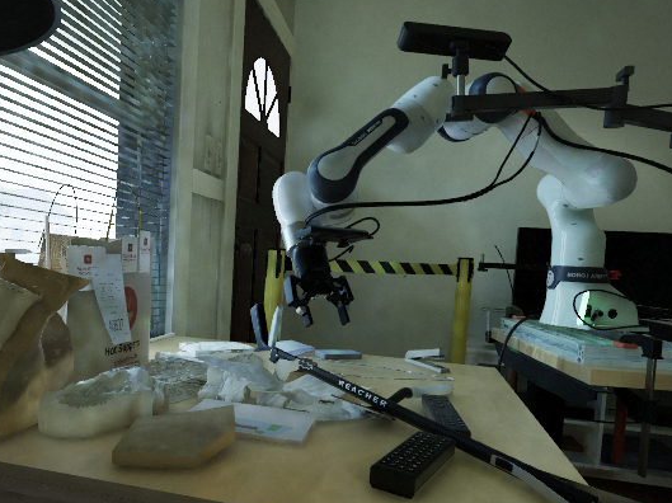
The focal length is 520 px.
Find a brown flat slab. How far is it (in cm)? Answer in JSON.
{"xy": [161, 447], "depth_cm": 63.2}
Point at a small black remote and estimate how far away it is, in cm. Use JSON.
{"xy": [390, 476], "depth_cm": 58.6}
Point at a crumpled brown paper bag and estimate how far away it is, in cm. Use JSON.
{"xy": [15, 337], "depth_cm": 70.8}
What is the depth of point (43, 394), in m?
0.764
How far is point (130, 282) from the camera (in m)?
1.046
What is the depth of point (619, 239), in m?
2.336
